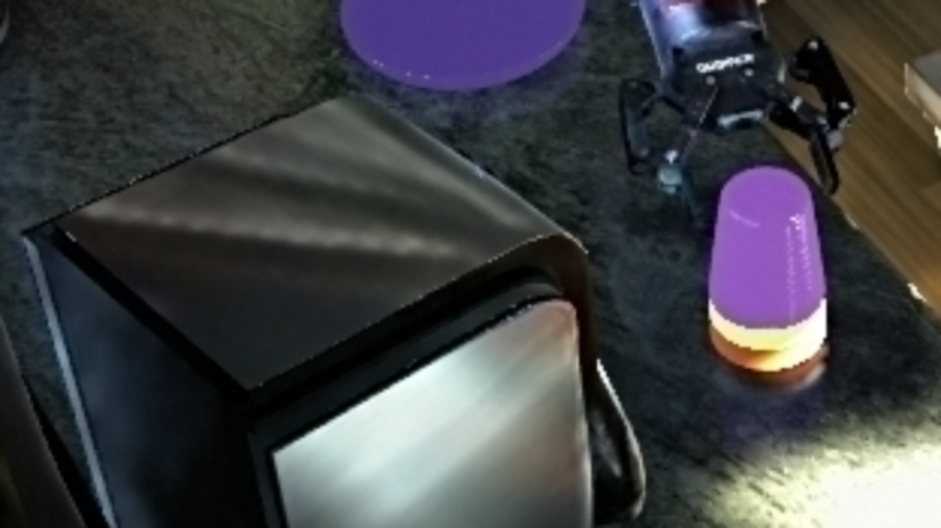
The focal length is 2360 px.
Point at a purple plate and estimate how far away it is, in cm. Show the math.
Pixel: (499, 10)
Opposite edges: (341, 10), (584, 10)
Size in pixels = 584 - 341 = 243 px
True size: about 18.5 cm
Distance from the camera = focal length * true size / size in pixels = 2360 * 18.5 / 243 = 179.7 cm
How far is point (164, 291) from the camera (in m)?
1.057
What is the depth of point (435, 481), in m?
1.099
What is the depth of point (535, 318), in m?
1.101
